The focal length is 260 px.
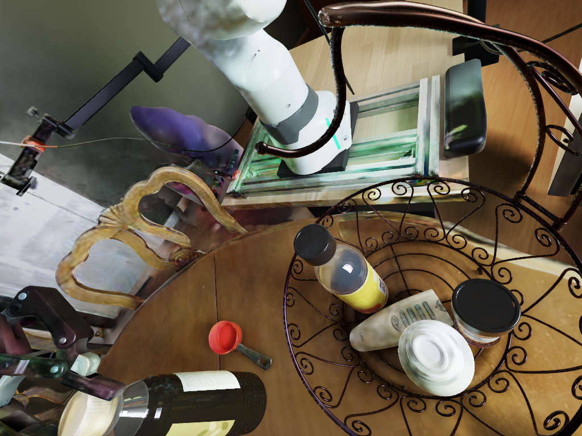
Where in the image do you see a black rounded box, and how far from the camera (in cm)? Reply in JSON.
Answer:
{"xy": [462, 133], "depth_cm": 46.2}

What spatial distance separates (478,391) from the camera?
0.287 meters

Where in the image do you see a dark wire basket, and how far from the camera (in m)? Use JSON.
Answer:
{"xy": [371, 12], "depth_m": 0.078}

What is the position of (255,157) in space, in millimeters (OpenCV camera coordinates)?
(-102, -173, 742)

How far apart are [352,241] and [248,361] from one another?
0.282m

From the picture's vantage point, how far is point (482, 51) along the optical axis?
588mm

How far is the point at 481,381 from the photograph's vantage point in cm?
30.3

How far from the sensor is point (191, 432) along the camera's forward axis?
0.237m

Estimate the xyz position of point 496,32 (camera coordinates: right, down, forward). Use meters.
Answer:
(0.074, -0.067, 0.094)

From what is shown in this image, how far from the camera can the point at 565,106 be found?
15.8cm

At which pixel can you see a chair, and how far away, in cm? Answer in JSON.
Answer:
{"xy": [129, 216], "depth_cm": 69.1}

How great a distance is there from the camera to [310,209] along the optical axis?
0.680 metres

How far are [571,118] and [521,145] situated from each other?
4.380 feet

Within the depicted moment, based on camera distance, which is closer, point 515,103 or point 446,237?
point 446,237

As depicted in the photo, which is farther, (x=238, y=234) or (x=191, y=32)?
(x=238, y=234)

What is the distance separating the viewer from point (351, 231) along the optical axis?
0.486m

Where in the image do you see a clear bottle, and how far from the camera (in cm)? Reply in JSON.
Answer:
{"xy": [358, 289], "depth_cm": 29.9}

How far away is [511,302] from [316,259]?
170mm

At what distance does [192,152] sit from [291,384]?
1117 millimetres

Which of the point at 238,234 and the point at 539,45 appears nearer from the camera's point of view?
the point at 539,45

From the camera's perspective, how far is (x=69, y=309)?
215 mm
